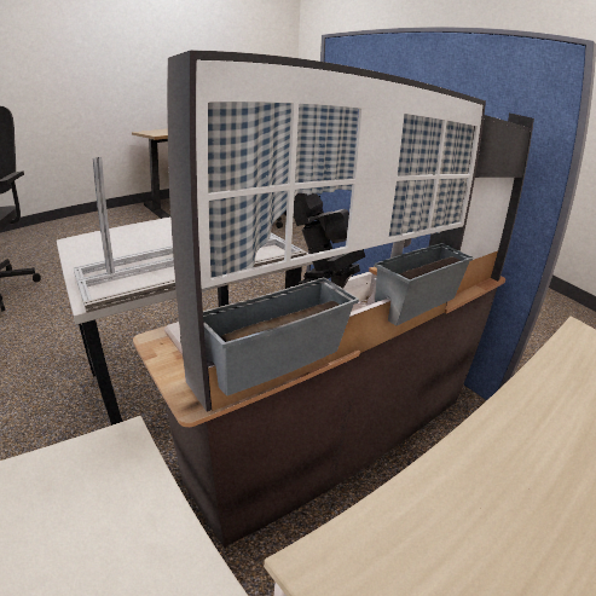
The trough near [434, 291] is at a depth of eighty-three centimetres.
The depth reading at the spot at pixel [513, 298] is one hundred twenty-one centimetres.
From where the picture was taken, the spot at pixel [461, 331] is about one hundred twelve centimetres away.
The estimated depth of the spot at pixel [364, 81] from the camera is fifty-two centimetres.
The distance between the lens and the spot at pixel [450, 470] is forty-five centimetres.
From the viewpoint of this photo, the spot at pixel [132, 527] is forty-four centimetres away.
